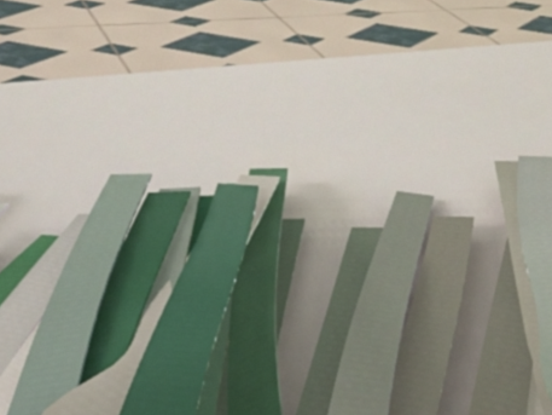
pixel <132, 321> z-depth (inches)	9.3
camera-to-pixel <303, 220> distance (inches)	13.1
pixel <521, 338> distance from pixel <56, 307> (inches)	3.3
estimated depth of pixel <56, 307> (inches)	9.7
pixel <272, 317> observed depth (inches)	10.2
